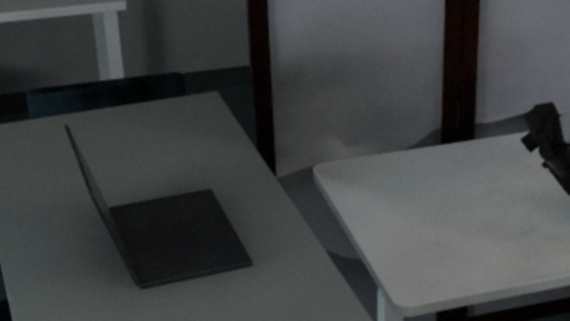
| deeper of the laptop computer at pixel column 200, row 249 and the spot at column 243, row 148 | the spot at column 243, row 148 |
| deeper of the spot at column 85, row 255 and the spot at column 449, row 43 | the spot at column 449, row 43 |
| deeper of the spot at column 239, row 318 and the spot at column 127, row 177 | the spot at column 127, row 177 |
| deeper of the spot at column 461, row 63 and the spot at column 467, row 292 | the spot at column 461, row 63 |
